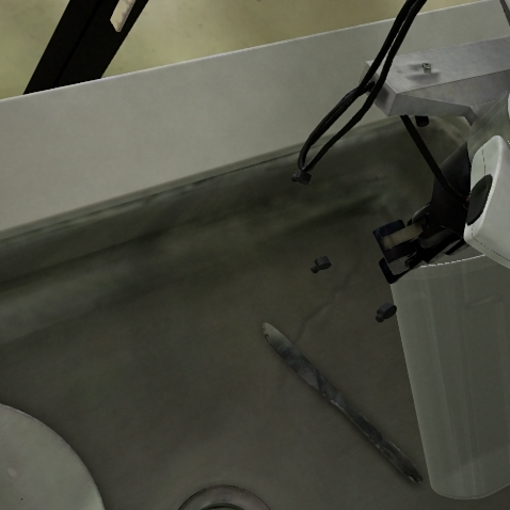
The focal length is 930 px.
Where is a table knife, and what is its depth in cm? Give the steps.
Pixel: (306, 369)
Edges: (262, 326), (421, 483)
Size in pixels = √((421 - 262)² + (483 - 326)²) = 223 px
Physical size ≈ 21.7 cm
Distance from the camera = focal length · physical size / size in pixels = 930 · 21.7 / 223 = 90.5 cm
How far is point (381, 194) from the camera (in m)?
1.003
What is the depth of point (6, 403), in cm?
74.9
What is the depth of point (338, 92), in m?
0.852
